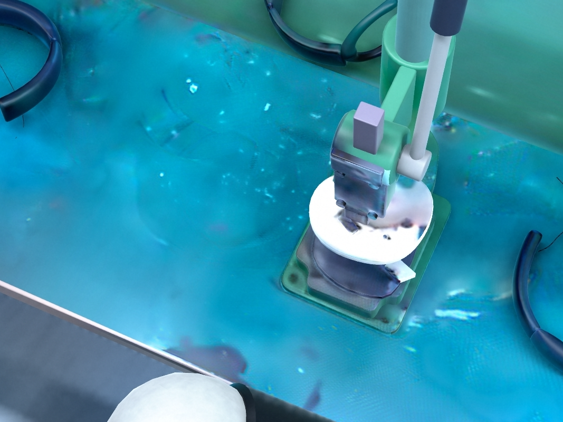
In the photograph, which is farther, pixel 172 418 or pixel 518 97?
pixel 518 97

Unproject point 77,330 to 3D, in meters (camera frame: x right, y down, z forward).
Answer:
(-0.340, 0.199, 1.875)

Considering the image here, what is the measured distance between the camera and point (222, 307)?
109.8cm

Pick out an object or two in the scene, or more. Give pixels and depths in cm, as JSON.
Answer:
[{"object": "press ram", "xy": [366, 136], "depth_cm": 86.4}, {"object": "dark blue open ring", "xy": [49, 71], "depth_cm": 116.9}]

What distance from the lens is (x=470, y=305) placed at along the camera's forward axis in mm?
1085

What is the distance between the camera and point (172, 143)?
3.842 feet

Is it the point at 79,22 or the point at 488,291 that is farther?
the point at 79,22

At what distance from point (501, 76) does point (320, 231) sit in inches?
11.84

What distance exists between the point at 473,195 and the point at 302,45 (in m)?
0.235

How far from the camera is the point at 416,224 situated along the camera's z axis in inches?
40.11

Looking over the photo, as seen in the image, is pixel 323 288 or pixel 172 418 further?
pixel 323 288

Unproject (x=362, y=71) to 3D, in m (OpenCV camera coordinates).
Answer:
(0.086, -0.148, 1.196)

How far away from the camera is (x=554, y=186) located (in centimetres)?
112.8

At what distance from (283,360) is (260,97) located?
28.7 centimetres

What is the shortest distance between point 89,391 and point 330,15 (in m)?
0.872

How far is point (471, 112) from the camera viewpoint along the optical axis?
1.170 m

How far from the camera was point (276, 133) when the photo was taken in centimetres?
116.9

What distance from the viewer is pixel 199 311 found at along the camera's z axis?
1.097 meters
